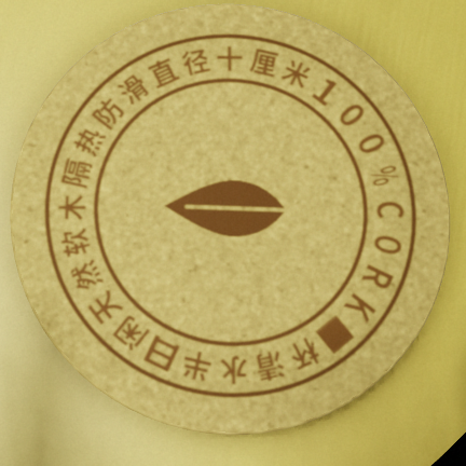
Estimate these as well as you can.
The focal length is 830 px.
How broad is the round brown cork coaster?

The real-world width of the round brown cork coaster is close to 9.9 centimeters.

